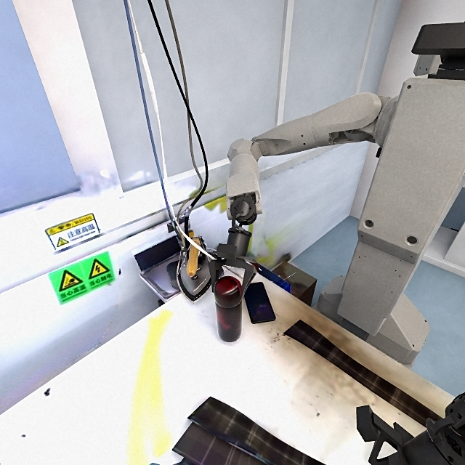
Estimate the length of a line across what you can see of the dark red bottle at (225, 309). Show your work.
True span ≈ 6.6 cm
Edges: (215, 309), (241, 309)
Span in pixels = 241 − 215 = 26 px
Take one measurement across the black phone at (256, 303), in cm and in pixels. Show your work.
True span ≈ 7.9 cm
Edges: (246, 306), (269, 300)
Span in pixels = √((269 − 246)² + (306 − 300)²) = 24 px
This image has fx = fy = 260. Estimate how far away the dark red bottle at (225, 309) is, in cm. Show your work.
Distance = focal length × true span ÷ span in pixels = 260 × 6.6 ÷ 26 = 66.0 cm
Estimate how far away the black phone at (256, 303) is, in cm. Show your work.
Distance = focal length × true span ÷ span in pixels = 260 × 7.9 ÷ 24 = 85.6 cm
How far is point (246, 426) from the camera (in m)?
0.553
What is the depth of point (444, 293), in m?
1.878
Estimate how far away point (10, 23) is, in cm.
56.6
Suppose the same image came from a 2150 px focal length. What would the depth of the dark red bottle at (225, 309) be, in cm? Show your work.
Distance = focal length × true span ÷ span in pixels = 2150 × 6.6 ÷ 26 = 545.8 cm
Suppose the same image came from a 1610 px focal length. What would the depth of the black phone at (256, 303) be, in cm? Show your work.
Distance = focal length × true span ÷ span in pixels = 1610 × 7.9 ÷ 24 = 530.0 cm
